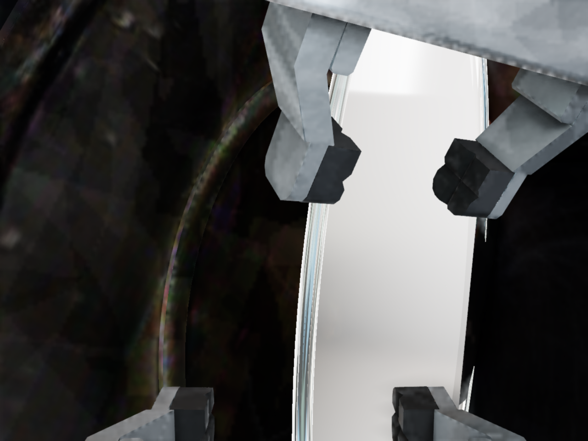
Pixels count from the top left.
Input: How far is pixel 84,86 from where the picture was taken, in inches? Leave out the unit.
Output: 7.7
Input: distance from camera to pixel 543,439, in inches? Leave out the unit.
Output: 16.7
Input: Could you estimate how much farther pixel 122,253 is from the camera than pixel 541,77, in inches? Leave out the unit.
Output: 1.9
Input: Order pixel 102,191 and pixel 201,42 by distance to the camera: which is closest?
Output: pixel 102,191
